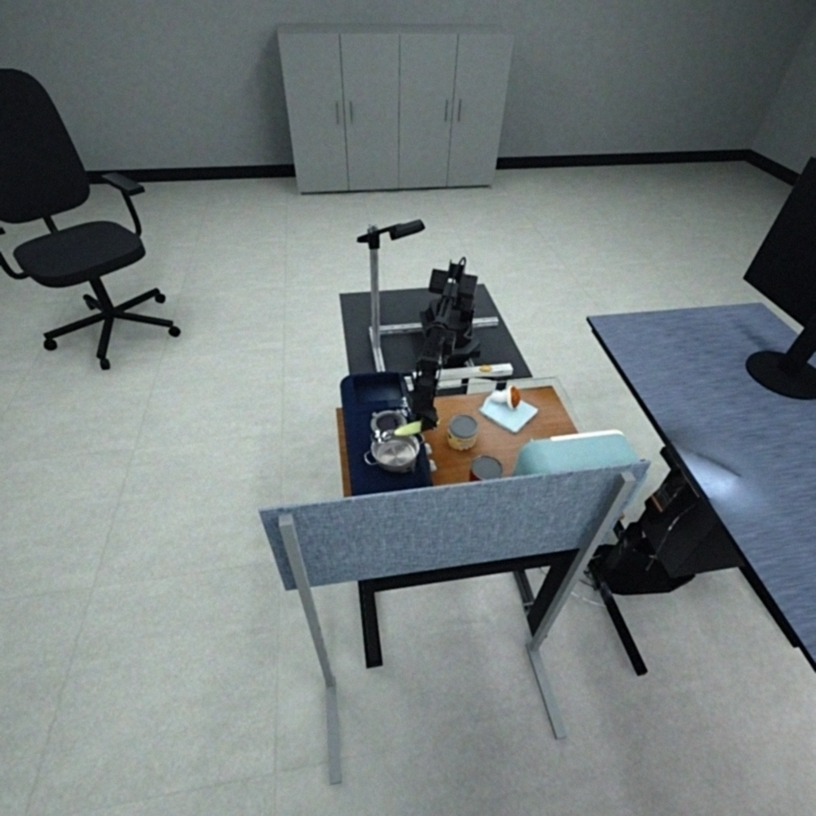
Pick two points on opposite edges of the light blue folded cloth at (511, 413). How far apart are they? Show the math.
True size ≈ 12.1 cm
Opposite edges: (486, 398), (526, 422)
Size in pixels = √((526 − 486)² + (422 − 398)²) = 47 px
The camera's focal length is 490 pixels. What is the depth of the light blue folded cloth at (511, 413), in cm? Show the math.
Distance from the camera = focal length × true size ÷ size in pixels = 490 × 12.1 ÷ 47 = 126.1 cm
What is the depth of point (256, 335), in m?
2.600
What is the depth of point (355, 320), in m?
1.579
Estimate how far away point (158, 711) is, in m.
1.364
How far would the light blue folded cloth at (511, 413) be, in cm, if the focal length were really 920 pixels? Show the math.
Distance from the camera = focal length × true size ÷ size in pixels = 920 × 12.1 ÷ 47 = 236.9 cm
